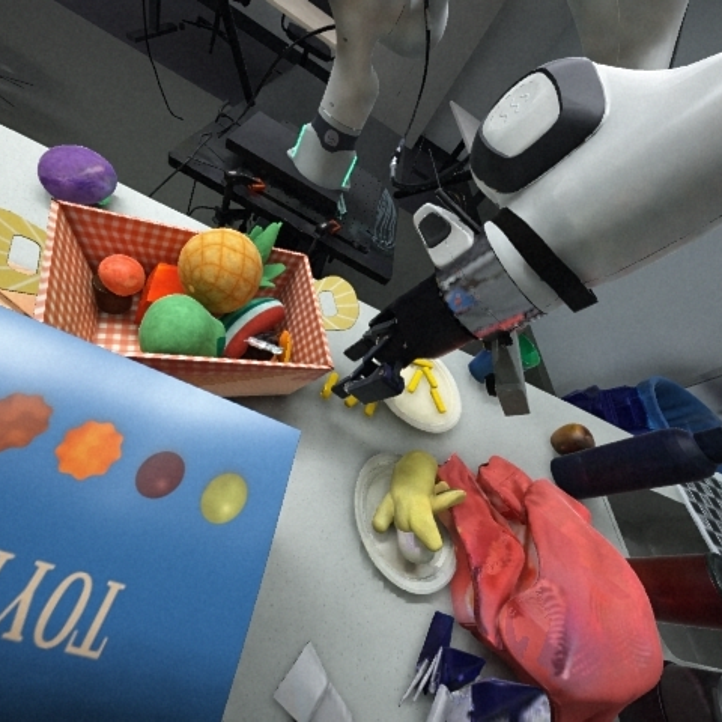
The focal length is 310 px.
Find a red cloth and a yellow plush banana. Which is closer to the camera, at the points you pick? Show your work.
Red cloth: at (551, 624), depth ≈ 29.3 cm
Yellow plush banana: at (417, 482), depth ≈ 35.8 cm
Comparison: 29.3 < 35.8
Closer: red cloth
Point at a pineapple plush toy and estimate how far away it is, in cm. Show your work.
Position in the image: (221, 263)
Opposite edges: (228, 228), (236, 309)
Span in the image = sqrt((236 - 228)^2 + (309 - 228)^2) = 81 px
True span ≈ 7.9 cm
Depth = focal length * true span / span in the image = 310 * 7.9 / 81 = 30.2 cm
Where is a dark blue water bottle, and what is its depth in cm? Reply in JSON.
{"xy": [590, 477], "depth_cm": 49.7}
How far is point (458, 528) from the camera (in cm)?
36.3
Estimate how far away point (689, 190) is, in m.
0.160
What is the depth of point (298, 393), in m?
0.412
